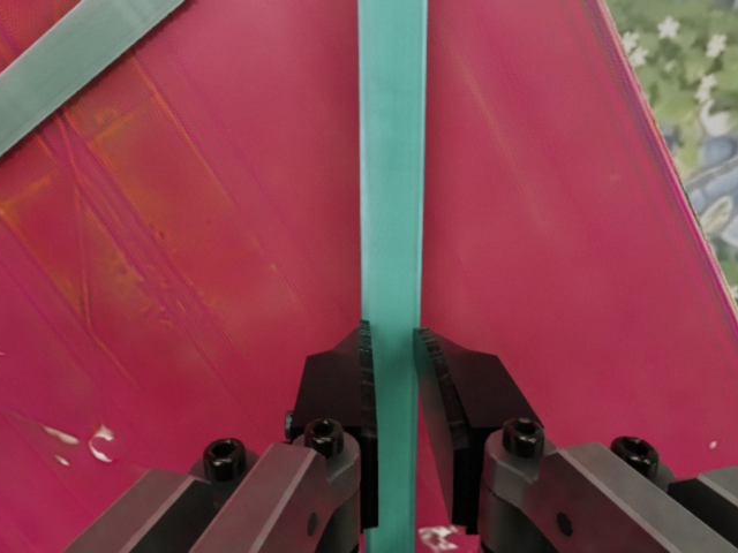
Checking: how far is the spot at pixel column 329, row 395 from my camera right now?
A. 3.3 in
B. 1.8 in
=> A.
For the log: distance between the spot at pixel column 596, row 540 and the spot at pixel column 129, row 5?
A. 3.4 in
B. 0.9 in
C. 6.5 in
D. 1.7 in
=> C.
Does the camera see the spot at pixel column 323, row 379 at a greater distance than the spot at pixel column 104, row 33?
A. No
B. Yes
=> A.
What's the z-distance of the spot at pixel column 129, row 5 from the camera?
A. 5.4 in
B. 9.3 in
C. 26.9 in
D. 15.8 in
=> A.
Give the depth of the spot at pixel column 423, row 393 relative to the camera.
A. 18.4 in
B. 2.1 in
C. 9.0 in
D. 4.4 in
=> D.
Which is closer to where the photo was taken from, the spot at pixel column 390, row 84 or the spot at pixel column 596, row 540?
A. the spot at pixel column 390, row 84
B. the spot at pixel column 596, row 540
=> B.
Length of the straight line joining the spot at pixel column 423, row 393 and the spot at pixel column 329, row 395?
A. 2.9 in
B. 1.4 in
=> B.
